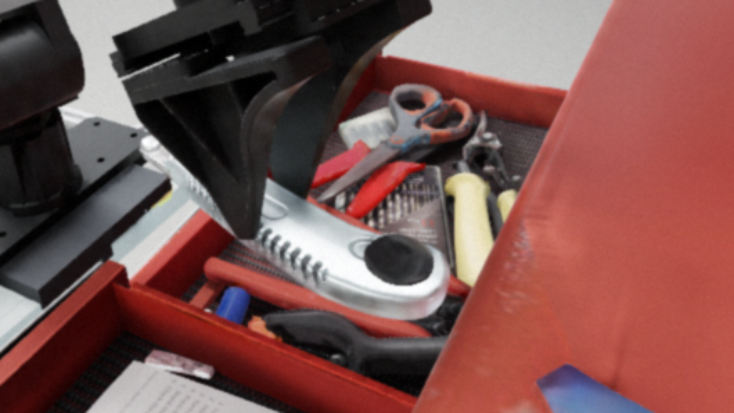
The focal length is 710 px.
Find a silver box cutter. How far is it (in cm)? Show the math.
Location: (384, 264)
Opposite edges: (329, 300), (359, 227)
Size in pixels = sqrt((359 - 329)**2 + (300 - 227)**2) = 79 px
Real size ~ 3.5 cm
Distance from the camera = focal length * real size / size in pixels = 710 * 3.5 / 79 = 31.5 cm
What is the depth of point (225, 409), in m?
0.32
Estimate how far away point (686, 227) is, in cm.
24.2
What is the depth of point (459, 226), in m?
0.45
